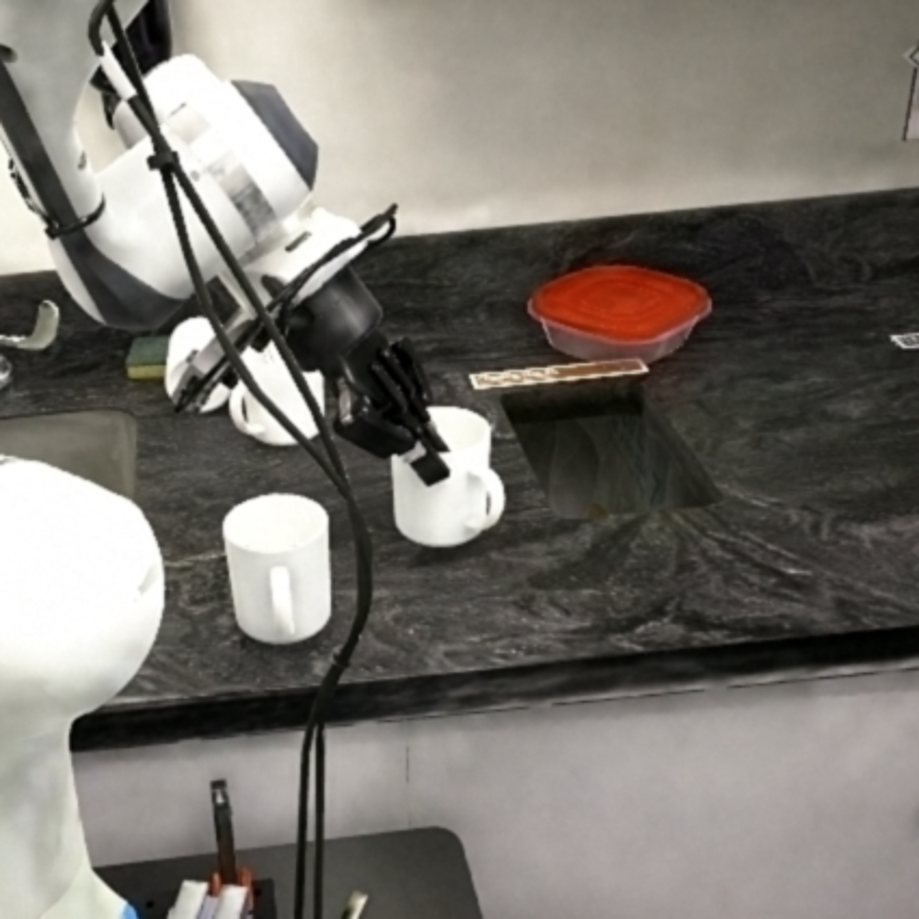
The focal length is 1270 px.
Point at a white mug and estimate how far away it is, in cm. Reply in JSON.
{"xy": [286, 604], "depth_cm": 89.1}
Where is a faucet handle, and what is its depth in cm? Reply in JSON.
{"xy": [42, 329], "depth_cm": 130.4}
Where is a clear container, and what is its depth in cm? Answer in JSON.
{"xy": [569, 338], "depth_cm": 131.5}
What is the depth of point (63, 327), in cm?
140.9
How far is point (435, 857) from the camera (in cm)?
92.1
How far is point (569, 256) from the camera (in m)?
1.41
